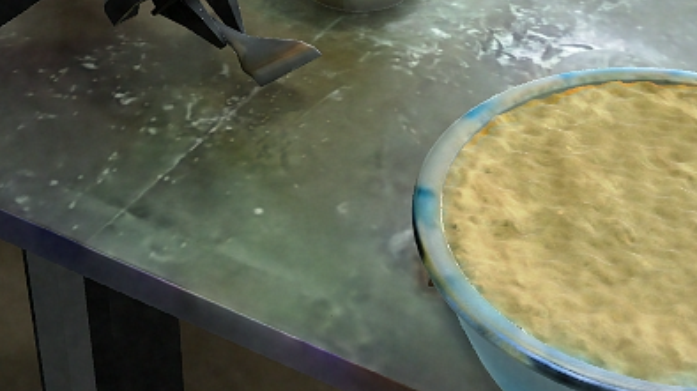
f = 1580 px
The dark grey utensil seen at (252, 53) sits 5.2 feet from the camera.
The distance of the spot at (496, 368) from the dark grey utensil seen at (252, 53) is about 1.6 feet.
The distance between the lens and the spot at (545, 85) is 4.6 feet.
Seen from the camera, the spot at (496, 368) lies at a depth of 4.1 feet.
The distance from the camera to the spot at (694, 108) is 4.6 feet.
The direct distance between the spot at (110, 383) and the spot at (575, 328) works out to 3.7 feet.
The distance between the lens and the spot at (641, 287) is 4.0 feet.
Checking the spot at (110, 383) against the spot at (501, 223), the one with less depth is the spot at (501, 223).
